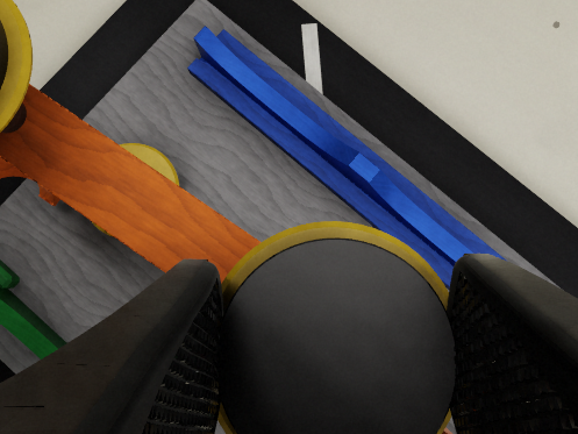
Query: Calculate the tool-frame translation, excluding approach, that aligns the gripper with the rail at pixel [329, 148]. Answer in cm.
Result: right: 0.7 centimetres, down: 1.6 centimetres
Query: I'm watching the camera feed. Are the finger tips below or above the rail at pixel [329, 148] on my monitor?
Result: below
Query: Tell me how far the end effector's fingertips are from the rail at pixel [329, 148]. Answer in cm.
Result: around 16.4 centimetres
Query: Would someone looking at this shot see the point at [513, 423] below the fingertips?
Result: yes
